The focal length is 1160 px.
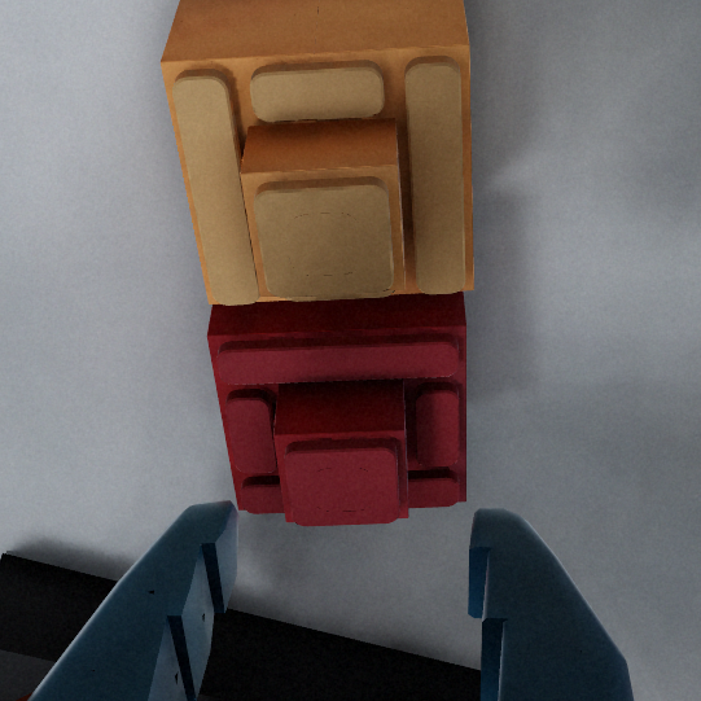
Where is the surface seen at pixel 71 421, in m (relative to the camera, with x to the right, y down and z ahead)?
(-0.043, 0.011, 0.180)

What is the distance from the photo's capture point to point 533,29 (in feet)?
0.449

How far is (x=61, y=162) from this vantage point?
0.493 ft

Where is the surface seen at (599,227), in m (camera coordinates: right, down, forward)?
(0.034, -0.017, 0.155)

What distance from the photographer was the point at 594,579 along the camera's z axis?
20.4 centimetres

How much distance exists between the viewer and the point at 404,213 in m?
0.131

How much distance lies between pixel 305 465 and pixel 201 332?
36mm

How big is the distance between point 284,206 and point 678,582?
122mm

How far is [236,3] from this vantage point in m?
0.129

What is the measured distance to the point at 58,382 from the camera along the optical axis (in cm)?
17.5

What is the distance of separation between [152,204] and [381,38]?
1.86 inches

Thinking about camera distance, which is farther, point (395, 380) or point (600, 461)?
point (600, 461)

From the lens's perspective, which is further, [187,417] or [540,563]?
[187,417]

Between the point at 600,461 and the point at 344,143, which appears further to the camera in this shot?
the point at 600,461

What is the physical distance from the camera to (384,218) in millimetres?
117

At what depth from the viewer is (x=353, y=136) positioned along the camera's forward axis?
12.0 cm

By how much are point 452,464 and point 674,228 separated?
1.73 inches
